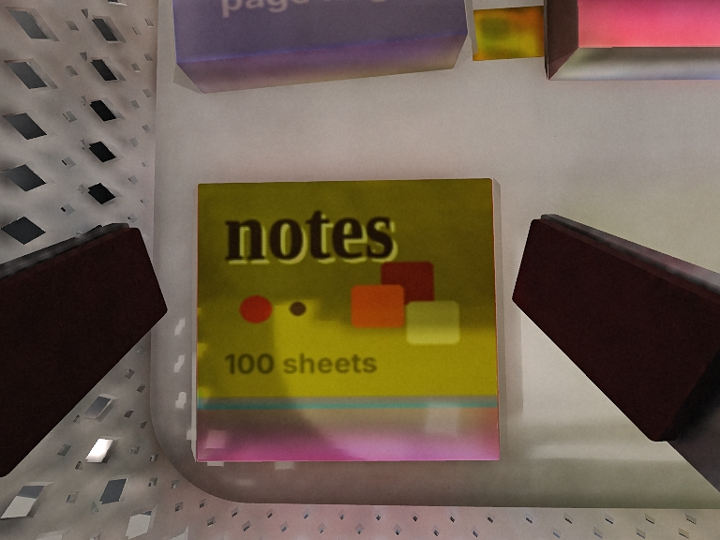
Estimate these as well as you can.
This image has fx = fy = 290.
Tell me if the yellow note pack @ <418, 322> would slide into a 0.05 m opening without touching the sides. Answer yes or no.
No
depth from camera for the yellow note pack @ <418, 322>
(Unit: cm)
7.8 cm
